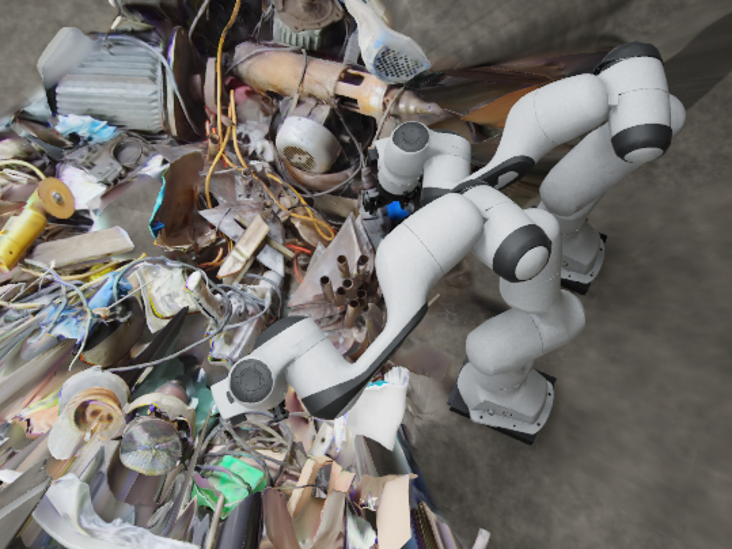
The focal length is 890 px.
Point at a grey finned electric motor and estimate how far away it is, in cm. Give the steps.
Location: (106, 71)
Opposite edges: (126, 32), (126, 130)
Apparent size = 130 − 32 = 98 px
True size ≈ 22.8 cm
Depth = focal length × true size ÷ apparent size = 890 × 22.8 ÷ 98 = 207.1 cm
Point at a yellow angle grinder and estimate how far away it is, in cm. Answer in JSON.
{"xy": [16, 241], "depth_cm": 202.7}
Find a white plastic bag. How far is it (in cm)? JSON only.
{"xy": [88, 532], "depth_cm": 167.5}
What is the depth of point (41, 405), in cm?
195.3
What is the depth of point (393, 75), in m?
1.992
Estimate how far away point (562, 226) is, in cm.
206.1
